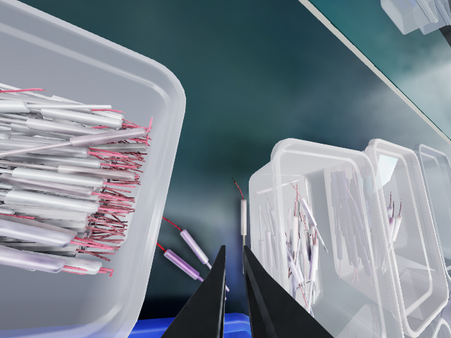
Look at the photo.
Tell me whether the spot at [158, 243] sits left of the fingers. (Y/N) Y
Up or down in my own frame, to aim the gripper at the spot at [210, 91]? In the tool frame, pointing straight at the spot at [210, 91] requires the gripper to move up.
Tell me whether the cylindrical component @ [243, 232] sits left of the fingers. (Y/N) N
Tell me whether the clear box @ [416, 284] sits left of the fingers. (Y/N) N
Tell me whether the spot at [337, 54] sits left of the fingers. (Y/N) N
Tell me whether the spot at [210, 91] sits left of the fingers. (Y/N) Y
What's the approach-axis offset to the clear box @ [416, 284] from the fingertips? Something like 5.3 centimeters.
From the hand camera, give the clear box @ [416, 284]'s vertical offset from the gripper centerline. Target offset 11.1 centimeters down.
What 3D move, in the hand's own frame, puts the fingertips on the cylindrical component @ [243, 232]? It's 1.2 centimeters right, 1.4 centimeters down and 3.7 centimeters forward in the gripper's frame.
